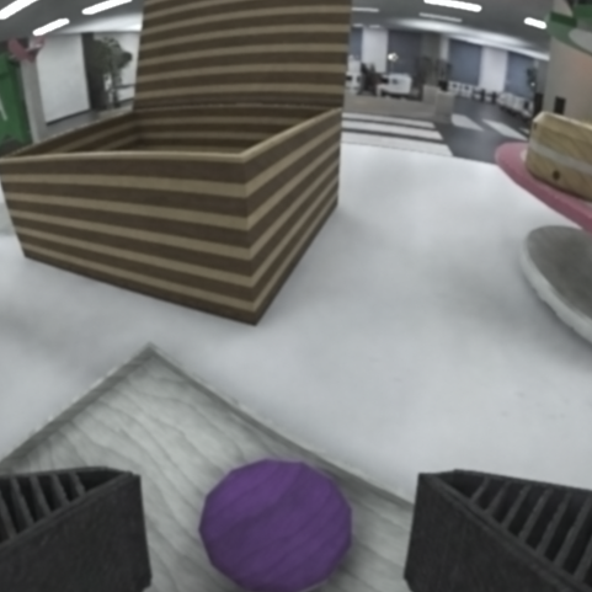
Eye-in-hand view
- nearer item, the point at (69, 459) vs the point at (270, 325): The point at (69, 459)
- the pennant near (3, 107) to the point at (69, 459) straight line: 11.7 inches
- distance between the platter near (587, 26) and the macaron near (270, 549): 9.9 inches
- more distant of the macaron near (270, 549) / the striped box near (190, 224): The striped box
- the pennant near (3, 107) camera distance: 8.0 inches
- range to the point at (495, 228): 9.7 inches
